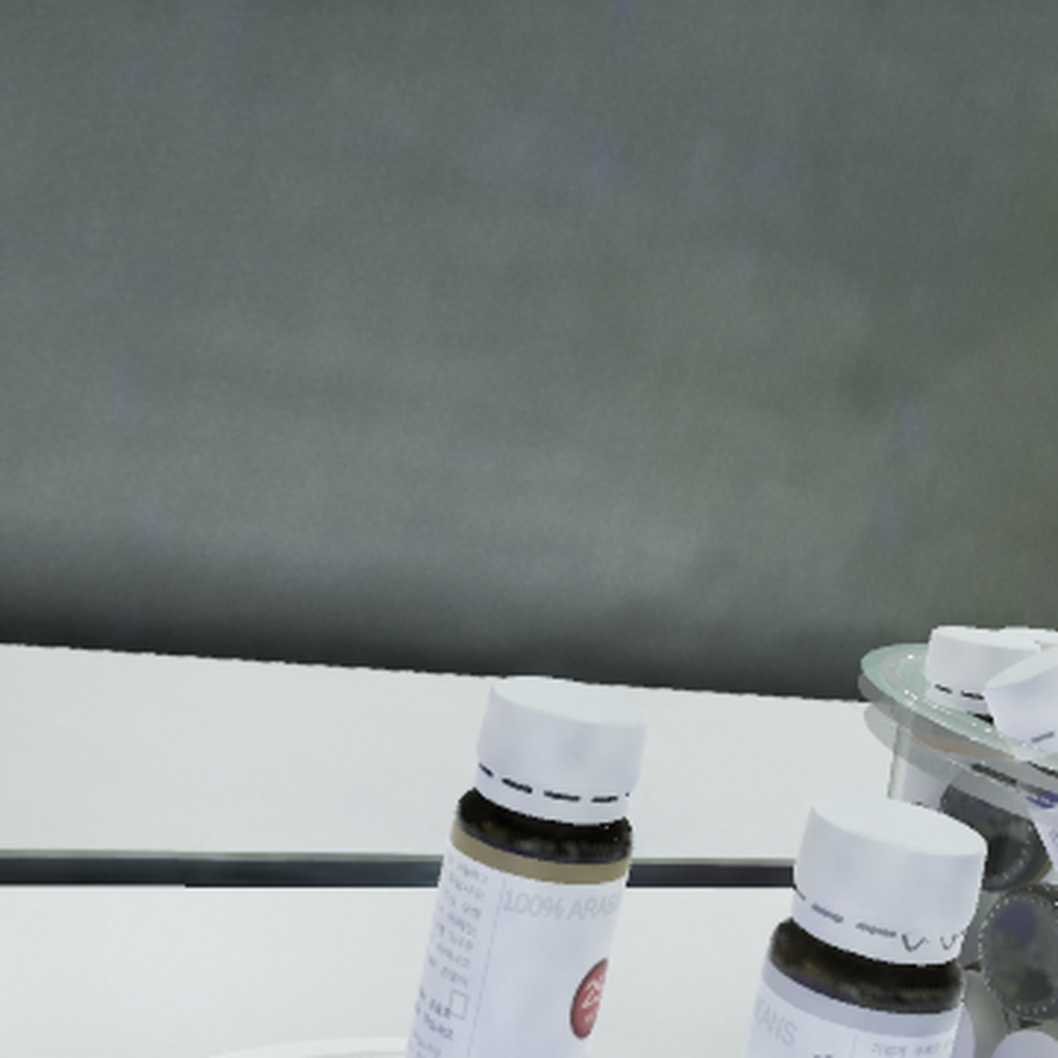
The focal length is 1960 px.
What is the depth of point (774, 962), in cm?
23.0
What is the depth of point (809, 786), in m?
0.559
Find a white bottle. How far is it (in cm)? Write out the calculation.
Location: (542, 897)
Edges: (432, 920), (610, 957)
Span in the image = sqrt((610 - 432)**2 + (957 - 920)**2) = 182 px
True span ~ 2.4 cm
Distance = focal length * true span / span in the image = 1960 * 2.4 / 182 = 25.8 cm
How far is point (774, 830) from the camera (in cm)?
50.8
